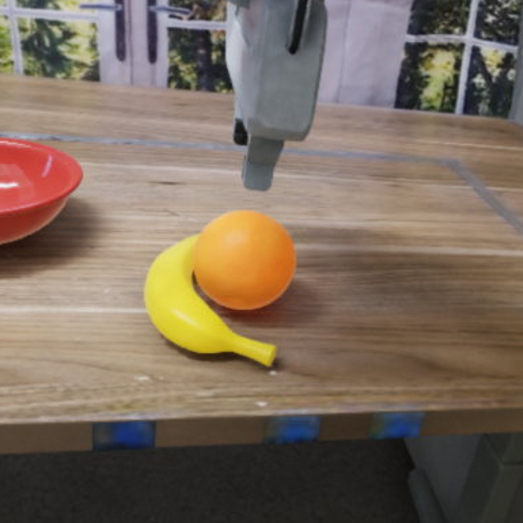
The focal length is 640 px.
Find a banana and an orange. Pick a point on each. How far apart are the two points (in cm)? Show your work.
Banana: pixel (197, 328), depth ≈ 42.1 cm
Orange: pixel (230, 258), depth ≈ 45.1 cm
Offset in the image plane ≈ 4.7 cm
Depth offset = 45.1 - 42.1 = 3.0 cm
Total distance = √(offset in the image plane² + depth offset²) = √(4.7² + 3.0²) = 5.6 cm
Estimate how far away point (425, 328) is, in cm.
50.6
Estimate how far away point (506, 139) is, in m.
1.037
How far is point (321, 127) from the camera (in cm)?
94.9
